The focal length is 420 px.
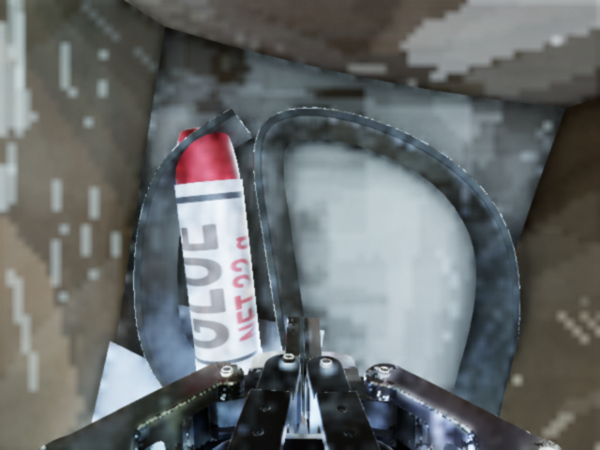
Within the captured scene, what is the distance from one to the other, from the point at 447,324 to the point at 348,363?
11.6cm

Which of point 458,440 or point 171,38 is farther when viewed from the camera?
point 171,38

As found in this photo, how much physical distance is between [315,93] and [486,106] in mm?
94

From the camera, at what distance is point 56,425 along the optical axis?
190 mm

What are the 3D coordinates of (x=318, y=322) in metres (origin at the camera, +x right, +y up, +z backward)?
(0.008, -0.041, -0.177)

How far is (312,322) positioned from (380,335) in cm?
8.2

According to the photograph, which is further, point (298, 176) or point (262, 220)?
point (298, 176)

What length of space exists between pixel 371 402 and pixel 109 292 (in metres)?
0.16

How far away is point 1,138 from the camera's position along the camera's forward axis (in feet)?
0.41

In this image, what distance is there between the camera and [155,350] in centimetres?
21.9

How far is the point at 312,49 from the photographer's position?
0.622 feet

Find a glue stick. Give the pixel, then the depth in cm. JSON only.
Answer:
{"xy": [200, 189], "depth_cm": 20.4}

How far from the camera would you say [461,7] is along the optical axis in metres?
0.11

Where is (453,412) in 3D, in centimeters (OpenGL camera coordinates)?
(4.1, -5.0, -11.3)

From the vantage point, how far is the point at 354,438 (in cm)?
9.8

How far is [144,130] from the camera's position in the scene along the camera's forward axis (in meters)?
0.23

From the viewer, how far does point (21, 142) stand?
133 millimetres

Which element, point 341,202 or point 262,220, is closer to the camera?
point 262,220
